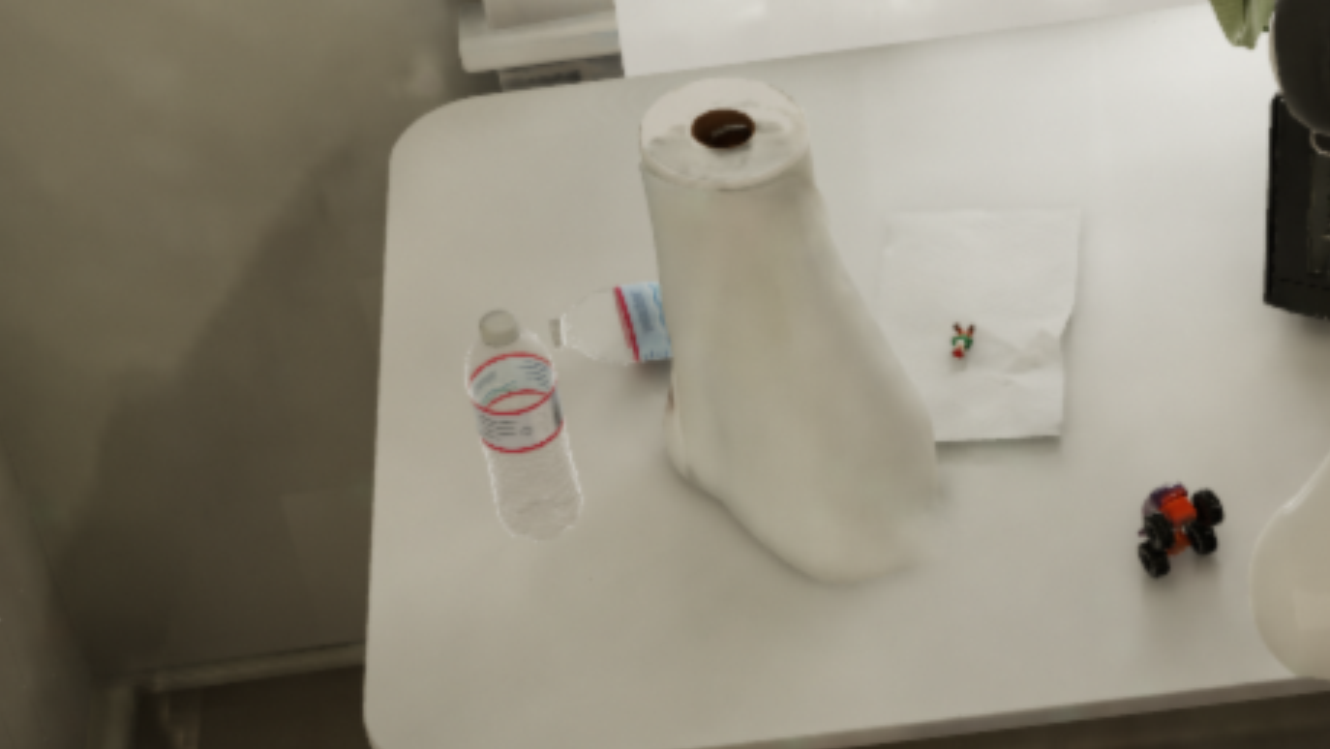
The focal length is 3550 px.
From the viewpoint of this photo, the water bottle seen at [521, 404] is 2.53 m away.
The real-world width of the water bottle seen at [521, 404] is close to 0.06 m.
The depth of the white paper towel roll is 2.56 m.
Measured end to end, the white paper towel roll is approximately 0.37 m.
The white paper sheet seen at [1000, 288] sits 2.77 m from the camera.
